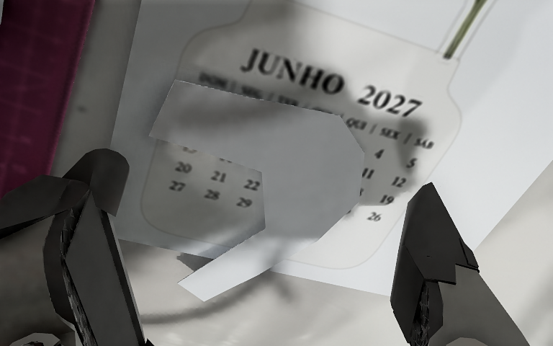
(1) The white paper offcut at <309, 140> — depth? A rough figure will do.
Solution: 13 centimeters
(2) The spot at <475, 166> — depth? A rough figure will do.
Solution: 14 centimeters
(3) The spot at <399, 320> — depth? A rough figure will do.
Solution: 12 centimeters
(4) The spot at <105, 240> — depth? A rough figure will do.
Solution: 10 centimeters
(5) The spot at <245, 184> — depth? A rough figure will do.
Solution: 14 centimeters
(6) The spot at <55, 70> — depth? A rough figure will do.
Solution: 12 centimeters
